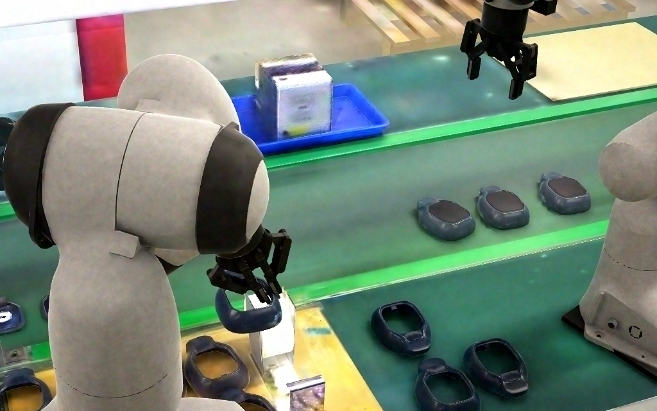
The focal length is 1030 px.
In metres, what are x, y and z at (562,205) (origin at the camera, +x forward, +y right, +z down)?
(2.016, 0.456, 0.001)

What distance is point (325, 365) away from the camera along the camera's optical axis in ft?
5.353

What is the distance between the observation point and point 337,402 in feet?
5.134

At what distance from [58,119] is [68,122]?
1.1 centimetres

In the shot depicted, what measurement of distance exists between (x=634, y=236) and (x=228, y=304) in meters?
0.641

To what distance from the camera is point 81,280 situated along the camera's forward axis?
80.4 centimetres

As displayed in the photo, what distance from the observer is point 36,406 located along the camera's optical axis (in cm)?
153.3

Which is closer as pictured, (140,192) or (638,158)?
(140,192)

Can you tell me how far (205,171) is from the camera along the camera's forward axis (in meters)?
0.806

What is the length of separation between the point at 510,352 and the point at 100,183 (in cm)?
101.6

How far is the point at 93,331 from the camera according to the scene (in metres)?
0.803

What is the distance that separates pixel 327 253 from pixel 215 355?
1.119 feet

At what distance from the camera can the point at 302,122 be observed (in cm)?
217.3

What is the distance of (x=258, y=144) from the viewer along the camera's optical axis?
217.3 cm

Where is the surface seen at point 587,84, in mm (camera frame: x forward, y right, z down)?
(2454, 615, -287)

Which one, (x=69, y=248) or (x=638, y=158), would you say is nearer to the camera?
(x=69, y=248)

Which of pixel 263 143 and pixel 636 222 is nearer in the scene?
pixel 636 222
